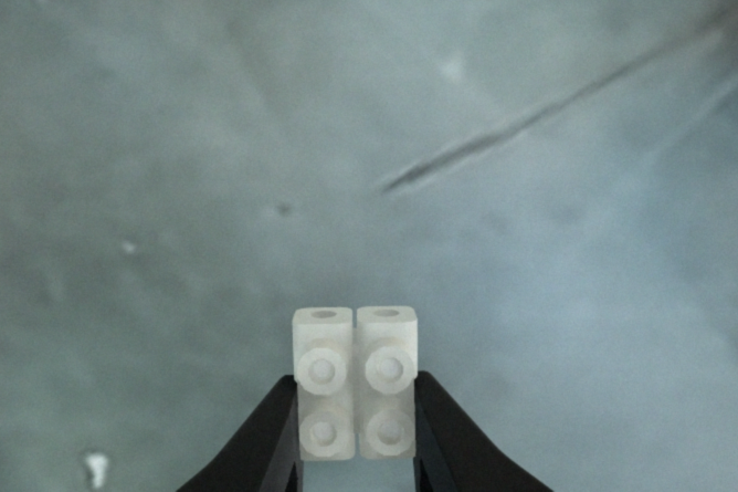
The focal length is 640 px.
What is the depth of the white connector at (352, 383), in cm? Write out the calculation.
Actual span ~ 1.9 cm
Opposite edges: (297, 384), (414, 382)
Apparent span = sqrt((414 - 297)**2 + (384 - 382)**2) = 117 px
Distance = focal length * actual span / apparent span = 640 * 1.9 / 117 = 10.4 cm
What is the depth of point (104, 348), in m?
0.161
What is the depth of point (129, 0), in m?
0.150
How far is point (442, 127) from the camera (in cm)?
15.3
